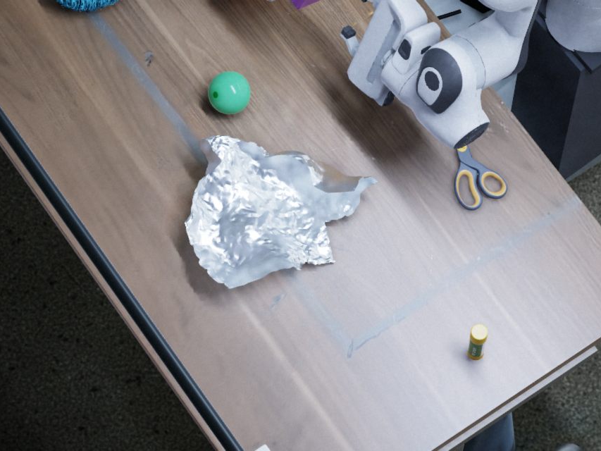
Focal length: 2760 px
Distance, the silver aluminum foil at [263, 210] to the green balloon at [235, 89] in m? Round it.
0.2
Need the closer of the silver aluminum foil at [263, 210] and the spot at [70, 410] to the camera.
silver aluminum foil at [263, 210]
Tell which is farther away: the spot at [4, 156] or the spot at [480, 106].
spot at [4, 156]
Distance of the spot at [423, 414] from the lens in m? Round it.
4.4
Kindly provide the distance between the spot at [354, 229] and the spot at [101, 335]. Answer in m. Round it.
1.0
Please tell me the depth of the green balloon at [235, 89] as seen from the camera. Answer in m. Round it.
4.5
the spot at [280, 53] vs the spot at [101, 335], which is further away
spot at [101, 335]
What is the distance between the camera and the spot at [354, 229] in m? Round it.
4.5
